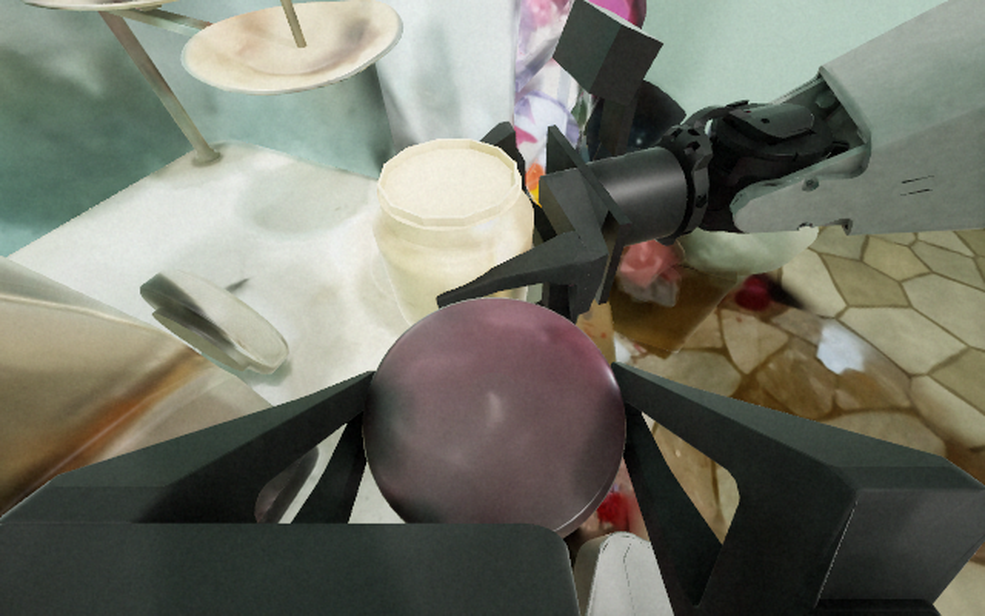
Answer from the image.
Query: How far forward is the beige machine component at <211, 330>, measured from the fingertips along where the gripper points? (in cm)
Result: 4.9 centimeters
Query: how to center the jaws on the beige thread holder at <363, 31>? left or right, up or down, how much
(in cm)
Result: Left 8.3 centimeters, up 14.6 centimeters
Query: Is the cream jar at <467, 200> right of the gripper or left of it?
Result: Left
Query: How far is the cream jar at <467, 200> in front of your fingers, counting only the direction they point? (in cm)
Result: 8.1 centimeters
Query: Teleop check — nudging the hand 8 centimeters forward, would it still be short of the beige thread holder at <363, 31>? (Y/N)
Result: Y
Query: Find how much the cream jar at <467, 200> is above or below the end effector axis, per the wrist camera. (in cm)
Result: Up 5.2 centimeters
Query: The beige machine component at <211, 330>, relative to the gripper: left side or right side?
Result: Left
